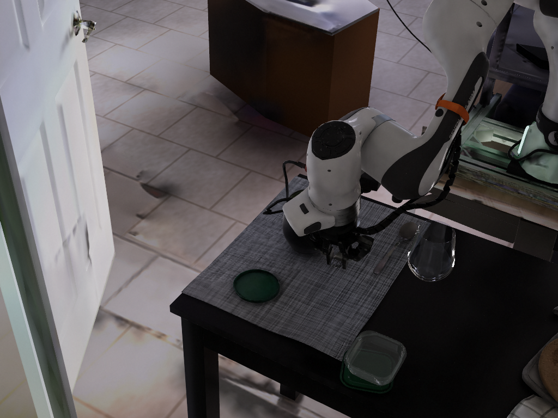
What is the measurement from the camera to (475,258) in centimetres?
147.8

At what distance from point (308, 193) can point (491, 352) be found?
431mm

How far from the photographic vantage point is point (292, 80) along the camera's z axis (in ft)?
10.16

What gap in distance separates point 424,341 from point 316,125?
1930 mm

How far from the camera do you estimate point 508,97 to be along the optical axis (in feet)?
6.17

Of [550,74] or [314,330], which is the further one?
[550,74]

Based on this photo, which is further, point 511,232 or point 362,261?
point 511,232

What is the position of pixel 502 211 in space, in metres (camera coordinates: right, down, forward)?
(0.519, 0.007, 1.689)

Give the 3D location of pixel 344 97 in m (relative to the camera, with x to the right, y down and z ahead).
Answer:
(0.277, -0.477, 3.103)

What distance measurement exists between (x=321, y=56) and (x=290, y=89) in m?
0.25

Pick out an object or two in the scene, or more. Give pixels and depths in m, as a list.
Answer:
- clear stemless glass (428, 256): 1.362 m
- spoon (407, 233): 1.527 m
- round green disc (260, 291): 1.382 m
- grey pot holder (531, 380): 1.219 m
- small food container (377, 355): 1.260 m

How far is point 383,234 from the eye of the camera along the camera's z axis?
1.53 m

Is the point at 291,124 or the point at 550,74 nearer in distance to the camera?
the point at 550,74

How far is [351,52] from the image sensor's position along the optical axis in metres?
2.99

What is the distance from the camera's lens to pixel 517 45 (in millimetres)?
1913

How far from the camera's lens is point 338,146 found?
1104mm

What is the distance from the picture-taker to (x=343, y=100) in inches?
122.47

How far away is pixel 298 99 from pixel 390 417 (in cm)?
207.9
